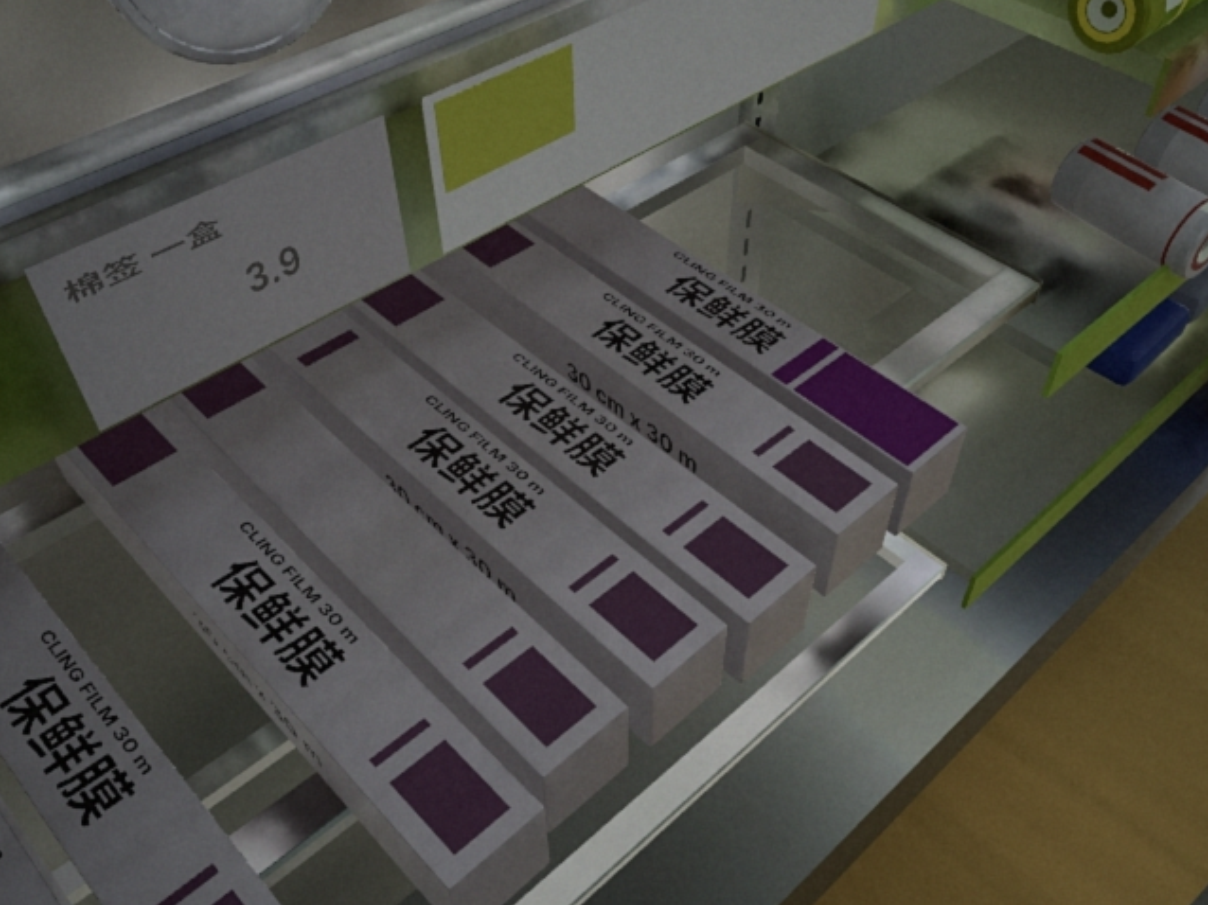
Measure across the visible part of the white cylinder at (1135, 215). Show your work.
Real size ≈ 5.1 cm
Endpoints: (1121, 243), (1160, 171)
Size in pixels = √((1160 - 1121)² + (243 - 171)²) = 82 px
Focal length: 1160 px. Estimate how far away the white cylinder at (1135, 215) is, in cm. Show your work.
Distance from the camera = focal length · real size / size in pixels = 1160 · 5.1 / 82 = 72.1 cm
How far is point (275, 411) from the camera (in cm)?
52.0
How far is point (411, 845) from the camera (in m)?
0.38
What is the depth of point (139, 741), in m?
0.41
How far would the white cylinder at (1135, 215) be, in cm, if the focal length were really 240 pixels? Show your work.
Distance from the camera = focal length · real size / size in pixels = 240 · 5.1 / 82 = 14.9 cm
